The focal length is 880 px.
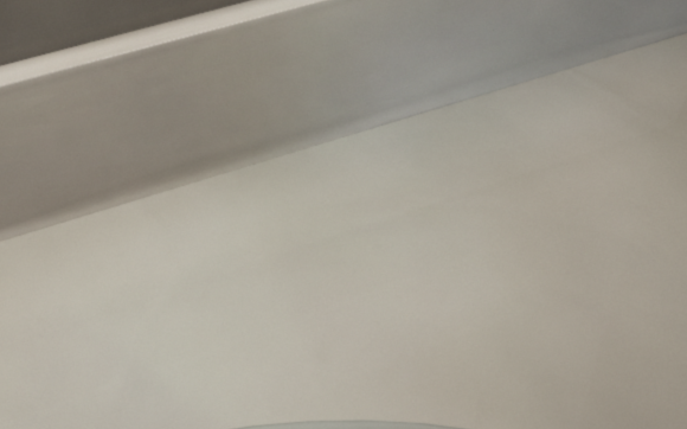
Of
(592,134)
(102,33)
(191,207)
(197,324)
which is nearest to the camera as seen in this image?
(197,324)

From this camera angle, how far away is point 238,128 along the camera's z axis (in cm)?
55.9

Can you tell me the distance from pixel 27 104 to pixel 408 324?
0.804 feet

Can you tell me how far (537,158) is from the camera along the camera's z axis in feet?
1.907

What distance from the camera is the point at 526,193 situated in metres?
0.555

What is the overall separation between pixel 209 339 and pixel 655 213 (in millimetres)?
273

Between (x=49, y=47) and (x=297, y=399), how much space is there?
0.805 feet

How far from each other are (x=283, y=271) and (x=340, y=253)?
0.118 feet

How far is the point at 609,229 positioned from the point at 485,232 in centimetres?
7.1

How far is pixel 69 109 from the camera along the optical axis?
1.647 feet

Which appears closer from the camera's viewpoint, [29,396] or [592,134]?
[29,396]

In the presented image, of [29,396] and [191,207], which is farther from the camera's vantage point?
[191,207]

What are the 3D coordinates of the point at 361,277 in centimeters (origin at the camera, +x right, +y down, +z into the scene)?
(1.0, 3.6, 50.1)

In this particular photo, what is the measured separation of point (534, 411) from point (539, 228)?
13.4 centimetres

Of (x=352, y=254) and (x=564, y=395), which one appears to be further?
(x=352, y=254)

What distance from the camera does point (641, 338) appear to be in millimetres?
467

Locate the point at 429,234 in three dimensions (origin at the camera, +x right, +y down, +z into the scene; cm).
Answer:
(5.0, 1.2, 52.8)

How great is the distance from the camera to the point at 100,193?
1.767 feet

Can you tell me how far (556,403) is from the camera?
0.436 m

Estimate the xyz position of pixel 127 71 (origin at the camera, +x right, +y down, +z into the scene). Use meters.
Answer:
(-0.125, -0.083, 0.507)

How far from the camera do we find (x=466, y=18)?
595 mm

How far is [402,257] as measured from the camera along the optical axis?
51.3 cm

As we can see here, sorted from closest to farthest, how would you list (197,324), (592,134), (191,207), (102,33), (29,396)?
(29,396)
(197,324)
(102,33)
(191,207)
(592,134)
